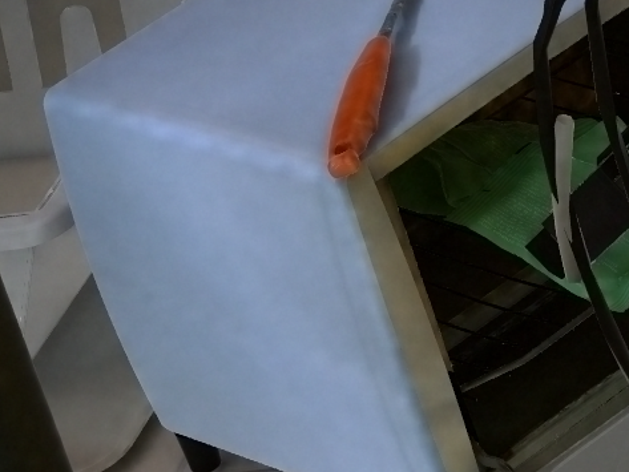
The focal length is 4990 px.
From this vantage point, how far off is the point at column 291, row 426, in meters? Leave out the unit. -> 2.20
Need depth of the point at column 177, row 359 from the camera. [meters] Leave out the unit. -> 2.25
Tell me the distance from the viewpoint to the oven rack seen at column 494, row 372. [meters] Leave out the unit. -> 2.15
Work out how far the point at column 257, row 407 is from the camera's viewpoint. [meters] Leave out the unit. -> 2.21
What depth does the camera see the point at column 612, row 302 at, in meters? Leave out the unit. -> 2.11
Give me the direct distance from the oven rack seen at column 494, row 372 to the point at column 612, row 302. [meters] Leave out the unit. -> 0.07
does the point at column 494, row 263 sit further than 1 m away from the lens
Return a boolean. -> True
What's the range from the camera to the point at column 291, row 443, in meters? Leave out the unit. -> 2.21
